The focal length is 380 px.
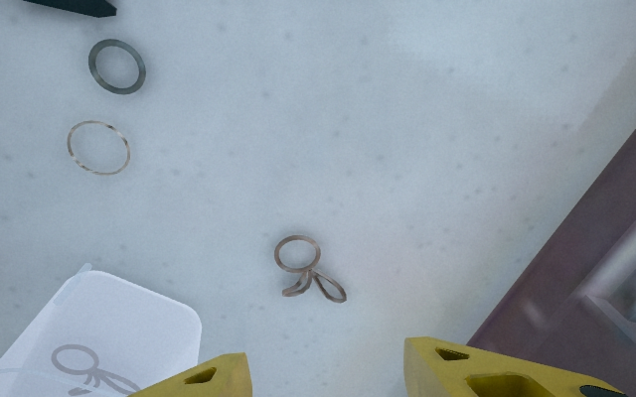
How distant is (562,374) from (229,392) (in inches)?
2.36

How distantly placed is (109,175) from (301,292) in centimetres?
9.2

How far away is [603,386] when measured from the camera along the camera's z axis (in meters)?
0.06

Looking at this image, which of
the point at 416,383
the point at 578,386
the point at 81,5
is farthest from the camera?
the point at 81,5

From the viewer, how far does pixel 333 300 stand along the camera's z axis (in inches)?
6.98

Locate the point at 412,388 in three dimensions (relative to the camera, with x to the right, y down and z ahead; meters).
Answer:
(0.021, 0.043, 0.085)

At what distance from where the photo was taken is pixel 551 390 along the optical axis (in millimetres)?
60

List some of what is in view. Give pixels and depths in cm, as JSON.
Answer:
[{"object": "dark grey ring", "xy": [90, 57], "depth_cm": 11.8}]

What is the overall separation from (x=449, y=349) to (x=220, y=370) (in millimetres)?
47

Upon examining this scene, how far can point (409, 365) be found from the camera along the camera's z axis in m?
0.09

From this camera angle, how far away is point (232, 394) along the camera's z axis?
75 millimetres

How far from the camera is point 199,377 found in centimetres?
7.7

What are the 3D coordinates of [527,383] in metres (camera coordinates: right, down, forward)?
(0.036, 0.032, 0.065)

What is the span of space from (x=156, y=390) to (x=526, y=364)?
0.224 feet

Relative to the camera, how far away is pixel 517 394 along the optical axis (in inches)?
2.67

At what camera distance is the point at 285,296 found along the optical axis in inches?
6.69

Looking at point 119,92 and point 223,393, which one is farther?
point 119,92
